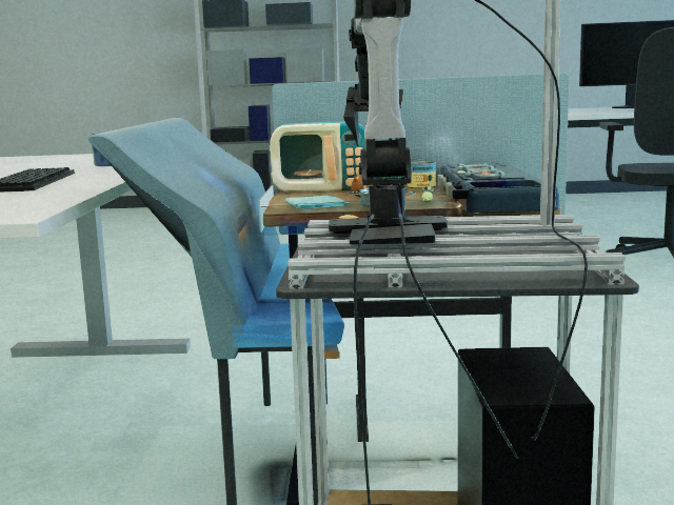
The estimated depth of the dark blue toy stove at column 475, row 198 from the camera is 1.48 m.
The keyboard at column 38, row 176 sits 1.93 m from the camera.
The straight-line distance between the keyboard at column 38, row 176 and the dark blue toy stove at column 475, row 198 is 1.10 m.
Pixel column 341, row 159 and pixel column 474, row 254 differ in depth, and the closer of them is pixel column 474, row 254.
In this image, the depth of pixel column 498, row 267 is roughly 1.10 m.
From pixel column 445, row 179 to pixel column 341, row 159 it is 0.26 m.
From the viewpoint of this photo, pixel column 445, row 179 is 1.72 m away.
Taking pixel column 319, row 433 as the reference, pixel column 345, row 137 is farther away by 0.33 m.
